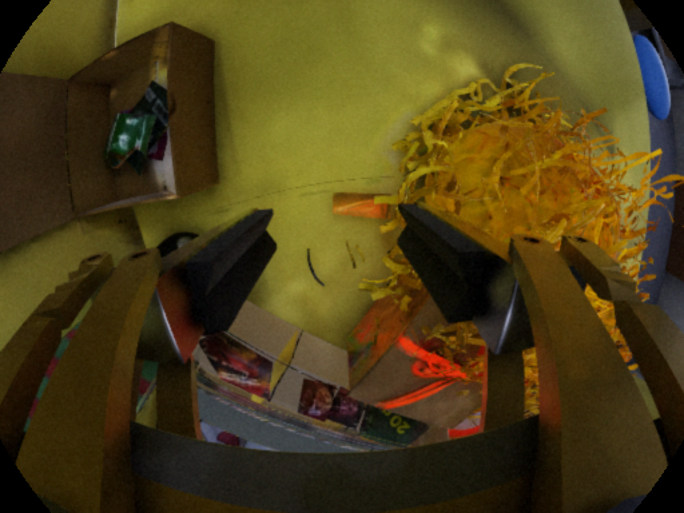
- How far from the camera would you say the dark green packet at pixel [154, 104] is? Answer in a sentence.
- The camera's distance to the dark green packet at pixel [154, 104] comes out to 134 millimeters.
- So how far away from us is the small orange block at pixel [360, 203] in this picture? Answer in a sentence.
- From the lens, the small orange block at pixel [360, 203] is about 173 millimeters away.
- Q: distance between the dark red rectangle at pixel [314, 400] and the dark green packet at pixel [154, 104]? Answer in a sentence.
- The distance separating the dark red rectangle at pixel [314, 400] and the dark green packet at pixel [154, 104] is roughly 241 millimeters.
- From where the camera sits, does the shredded paper tuft at pixel [438, 327] lie nearer than point [221, 250]?
- No
- Given point [408, 237] and the dark red rectangle at pixel [314, 400], return the one closer to the camera. Answer in a sentence.
- Of point [408, 237] and the dark red rectangle at pixel [314, 400], the one in front from the camera's view is point [408, 237].
- For point [466, 146] and point [476, 301], whose distance to the camera is larger? Answer in a sentence.
- When point [466, 146] and point [476, 301] are compared by camera distance, the farther is point [466, 146].
